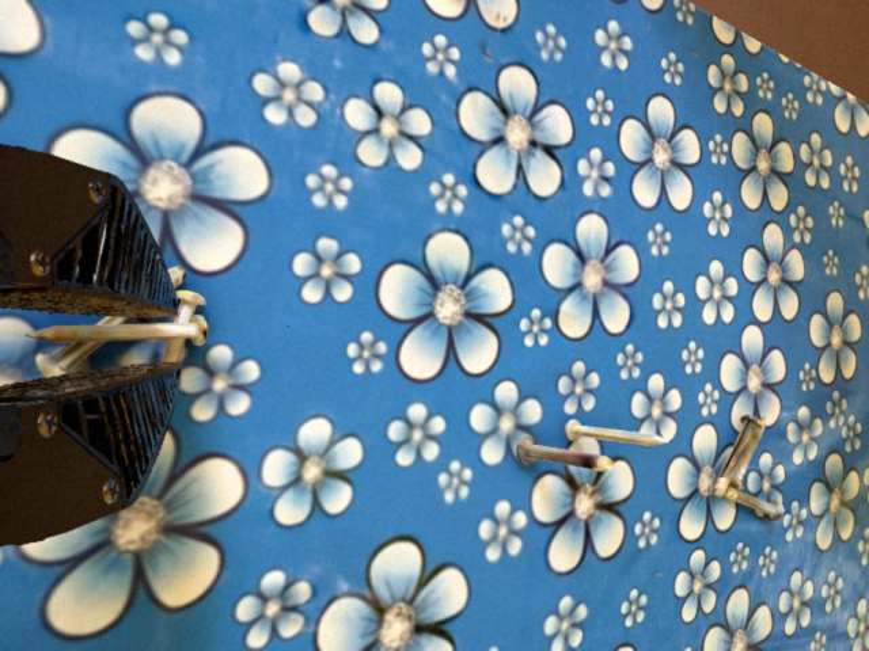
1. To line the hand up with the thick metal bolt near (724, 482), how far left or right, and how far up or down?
Roughly 0.204 m right and 0.076 m down.
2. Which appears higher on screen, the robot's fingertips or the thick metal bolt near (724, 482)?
The robot's fingertips are higher in the shot.
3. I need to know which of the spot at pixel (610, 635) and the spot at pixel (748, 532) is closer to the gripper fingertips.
The closer one is the spot at pixel (610, 635).
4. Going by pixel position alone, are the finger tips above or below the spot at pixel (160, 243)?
The finger tips appear below the spot at pixel (160, 243) in the image.
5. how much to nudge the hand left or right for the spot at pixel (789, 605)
0.254 m right.
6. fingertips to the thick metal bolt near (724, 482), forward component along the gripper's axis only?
It's 0.190 m.
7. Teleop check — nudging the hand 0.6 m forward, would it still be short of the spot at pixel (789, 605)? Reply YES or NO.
NO.
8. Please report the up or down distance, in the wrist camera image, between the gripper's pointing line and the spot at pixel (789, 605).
0.155 m down in the wrist view.
